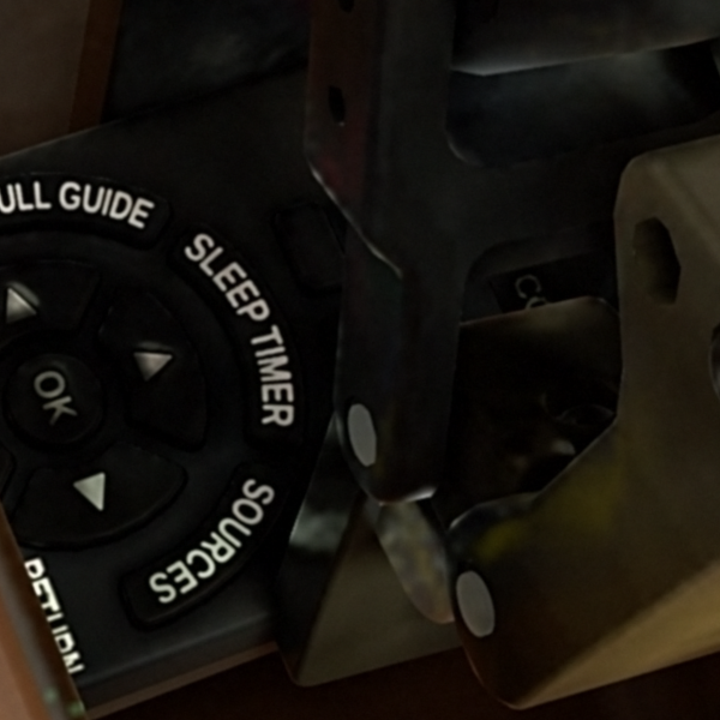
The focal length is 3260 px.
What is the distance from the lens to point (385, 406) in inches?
9.31

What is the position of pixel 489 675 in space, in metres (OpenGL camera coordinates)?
(0.009, -0.022, -0.230)

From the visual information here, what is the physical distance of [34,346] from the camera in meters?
0.282

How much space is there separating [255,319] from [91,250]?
0.016 meters

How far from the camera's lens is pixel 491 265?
24.3 cm

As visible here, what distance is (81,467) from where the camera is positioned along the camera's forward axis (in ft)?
0.909

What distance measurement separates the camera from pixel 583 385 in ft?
0.786

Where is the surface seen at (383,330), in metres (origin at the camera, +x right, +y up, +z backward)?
(0.002, 0.002, -0.234)

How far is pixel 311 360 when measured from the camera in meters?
0.284

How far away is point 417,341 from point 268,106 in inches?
2.67

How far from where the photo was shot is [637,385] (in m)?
0.198

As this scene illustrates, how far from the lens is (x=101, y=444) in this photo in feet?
0.917

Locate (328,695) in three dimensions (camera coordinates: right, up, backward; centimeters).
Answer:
(-0.3, -3.1, -30.7)

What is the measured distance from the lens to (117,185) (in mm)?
287
